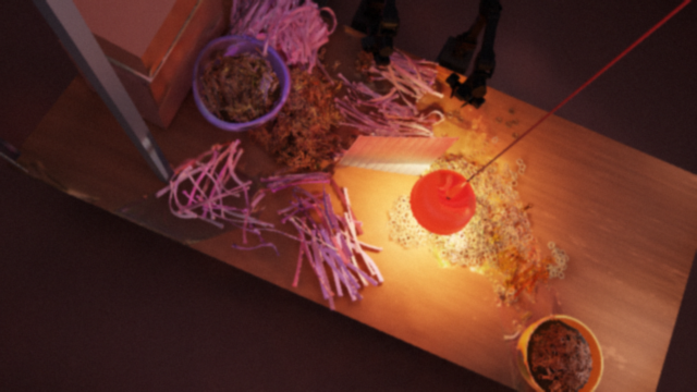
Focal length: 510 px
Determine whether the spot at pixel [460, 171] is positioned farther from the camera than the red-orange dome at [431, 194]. yes
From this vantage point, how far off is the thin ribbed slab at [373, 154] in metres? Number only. 2.02
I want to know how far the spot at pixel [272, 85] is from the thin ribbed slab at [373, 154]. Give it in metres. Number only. 0.54
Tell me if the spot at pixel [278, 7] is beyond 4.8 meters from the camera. no
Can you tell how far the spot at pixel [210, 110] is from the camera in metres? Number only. 2.13
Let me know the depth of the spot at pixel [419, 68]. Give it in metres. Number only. 2.39
